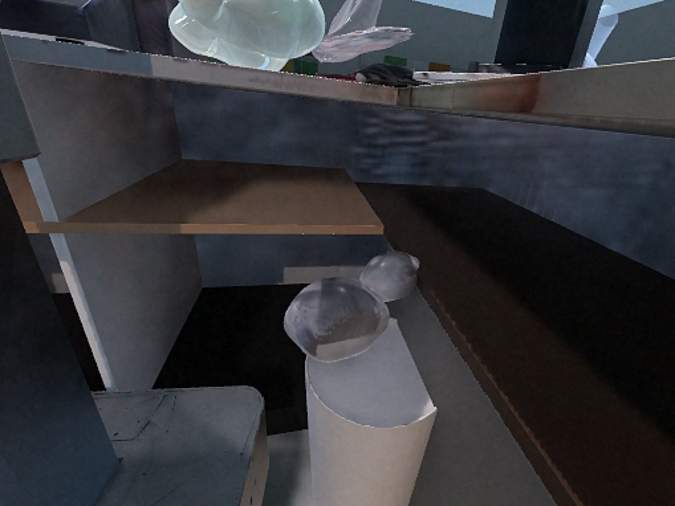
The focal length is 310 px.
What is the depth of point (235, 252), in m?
1.124
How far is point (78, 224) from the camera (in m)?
0.466
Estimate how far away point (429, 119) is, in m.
1.069
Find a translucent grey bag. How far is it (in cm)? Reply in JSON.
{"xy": [353, 309], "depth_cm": 38.4}
